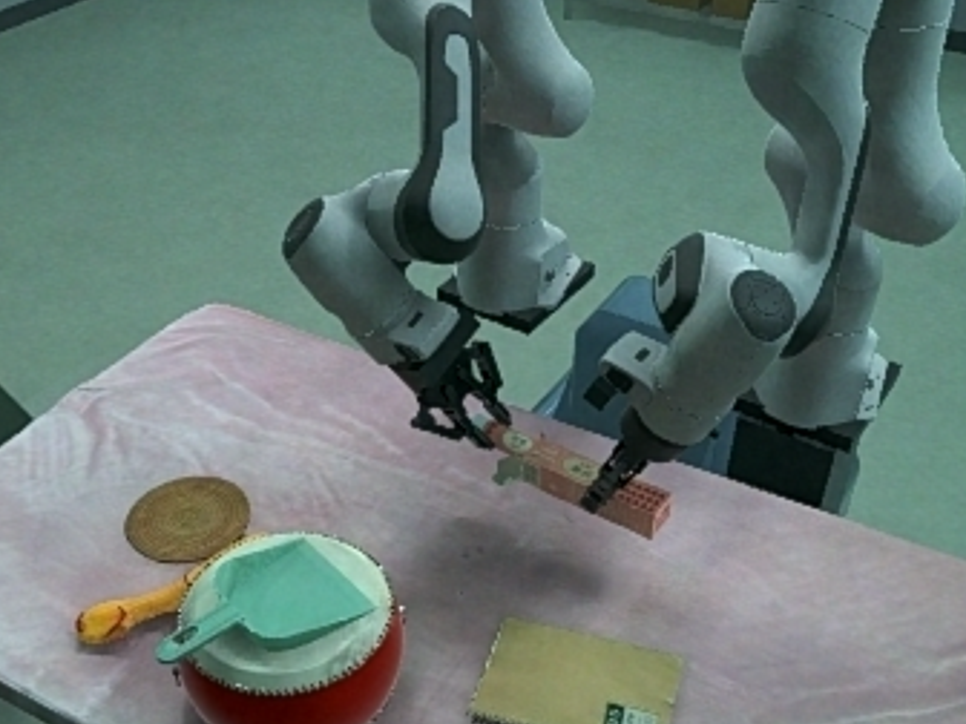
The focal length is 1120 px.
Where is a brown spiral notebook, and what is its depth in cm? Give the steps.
Pixel: (570, 699)
Endpoints: (486, 667), (669, 713)
Size in pixels = √((669 − 486)² + (713 − 667)²) = 189 px
Actual size ≈ 19.6 cm
Depth = focal length × actual size ÷ size in pixels = 1120 × 19.6 ÷ 189 = 116.1 cm
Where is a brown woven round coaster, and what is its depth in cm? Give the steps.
Pixel: (153, 527)
Endpoints: (126, 520), (250, 520)
Size in pixels = 250 − 126 = 124 px
Actual size ≈ 15.3 cm
Depth = focal length × actual size ÷ size in pixels = 1120 × 15.3 ÷ 124 = 138.2 cm
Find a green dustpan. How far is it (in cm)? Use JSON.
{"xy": [309, 593], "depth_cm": 112.6}
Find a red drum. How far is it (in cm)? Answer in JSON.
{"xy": [317, 696], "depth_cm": 106.2}
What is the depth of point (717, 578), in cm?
131.6
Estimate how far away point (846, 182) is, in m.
1.082
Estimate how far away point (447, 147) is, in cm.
112.1
